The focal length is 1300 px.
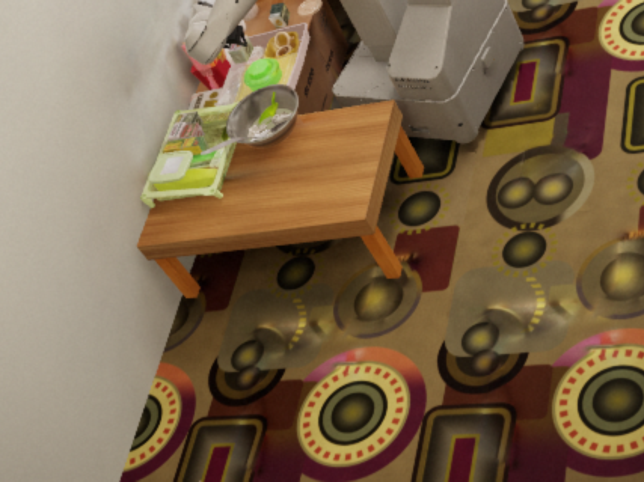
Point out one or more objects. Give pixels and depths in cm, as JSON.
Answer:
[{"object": "light green basket", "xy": [148, 196], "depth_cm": 434.2}, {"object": "small yellow container", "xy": [272, 44], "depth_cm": 468.4}, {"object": "pale green food container", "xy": [174, 170], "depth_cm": 436.7}, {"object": "plastic tray", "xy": [294, 77], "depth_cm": 449.3}]

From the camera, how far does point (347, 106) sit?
4.468m

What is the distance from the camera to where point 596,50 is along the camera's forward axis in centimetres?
442.2

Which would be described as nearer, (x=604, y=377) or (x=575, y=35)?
(x=604, y=377)

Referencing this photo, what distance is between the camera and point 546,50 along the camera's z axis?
4529mm

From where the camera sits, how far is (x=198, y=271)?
4.570 metres

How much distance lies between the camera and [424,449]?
3.685m

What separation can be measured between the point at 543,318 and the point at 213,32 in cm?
127.7

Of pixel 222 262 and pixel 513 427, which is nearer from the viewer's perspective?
pixel 513 427

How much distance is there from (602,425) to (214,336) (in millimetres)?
1403

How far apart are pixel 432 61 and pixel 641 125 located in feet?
2.277

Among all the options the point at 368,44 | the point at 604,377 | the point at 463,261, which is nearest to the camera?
the point at 604,377

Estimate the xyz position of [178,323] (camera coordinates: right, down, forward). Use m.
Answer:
(-0.488, 0.280, 4.447)

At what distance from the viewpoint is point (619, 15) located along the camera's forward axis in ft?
14.710

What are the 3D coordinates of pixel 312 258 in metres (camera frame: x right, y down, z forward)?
(-0.030, 0.058, 4.368)

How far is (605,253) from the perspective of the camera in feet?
12.639

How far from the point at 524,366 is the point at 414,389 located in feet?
1.107

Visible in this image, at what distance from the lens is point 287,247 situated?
4.454 m
